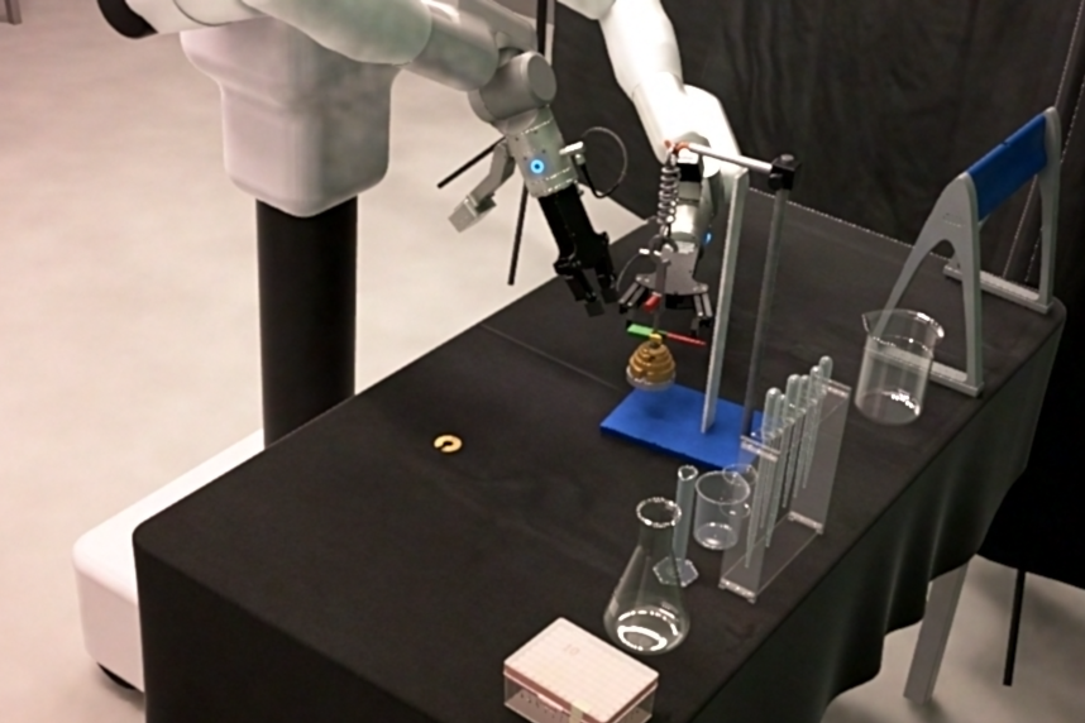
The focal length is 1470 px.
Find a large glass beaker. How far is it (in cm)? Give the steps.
Position in the image: (904, 353)
Edge pixels: (890, 425), (904, 309)
Apparent span = sqrt((904 - 890)^2 + (425 - 309)^2) = 117 px
Actual span: about 14.1 cm
Depth = focal length * actual span / apparent span = 1470 * 14.1 / 117 = 177.2 cm
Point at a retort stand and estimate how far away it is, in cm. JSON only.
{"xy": [717, 421], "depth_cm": 172.2}
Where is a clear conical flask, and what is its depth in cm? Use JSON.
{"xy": [634, 604], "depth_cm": 138.0}
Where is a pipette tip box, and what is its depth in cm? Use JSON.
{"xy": [560, 669], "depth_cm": 130.7}
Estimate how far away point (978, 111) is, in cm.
262.2
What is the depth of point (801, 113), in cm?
292.3
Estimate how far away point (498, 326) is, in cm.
188.0
